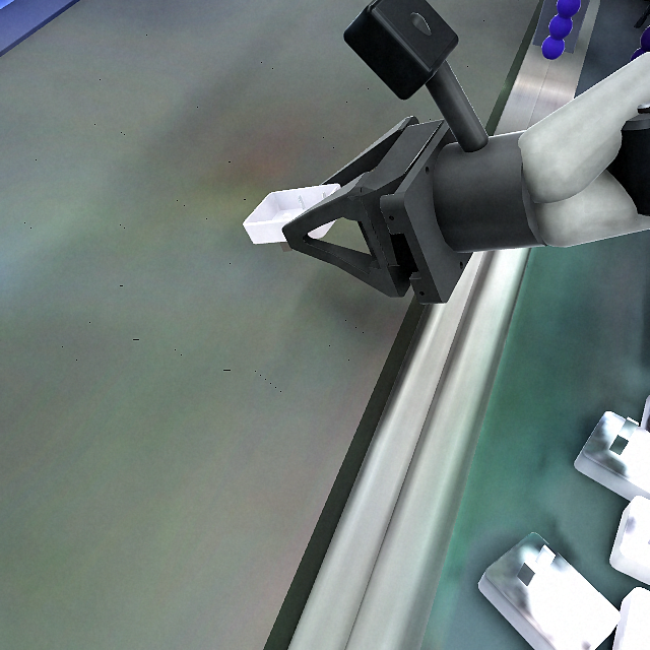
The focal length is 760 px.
| proximity winner the plug housing seen at x=532, y=578 vs the spot at x=75, y=139 | The plug housing seen at x=532, y=578 |
| nearer of the spot at x=140, y=194 and the spot at x=618, y=131 | The spot at x=618, y=131 |
| the spot at x=610, y=466 z-depth | 0.393 m |
| distance from camera to the spot at x=169, y=256 | 0.510 m |
| distance the spot at x=618, y=131 to the plug housing seen at x=532, y=578 | 0.204 m |
| camera depth of the spot at x=320, y=404 | 0.434 m |
